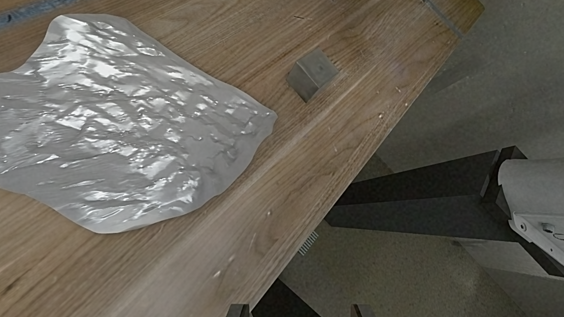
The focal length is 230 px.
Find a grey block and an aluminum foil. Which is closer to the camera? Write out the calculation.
Grey block: pixel (311, 75), depth: about 34.2 cm
Aluminum foil: pixel (152, 115), depth: about 29.7 cm
Compare the depths: 29.7 < 34.2
Closer: aluminum foil
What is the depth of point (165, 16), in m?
0.350
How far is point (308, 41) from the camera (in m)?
0.430
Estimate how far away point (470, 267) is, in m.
1.446
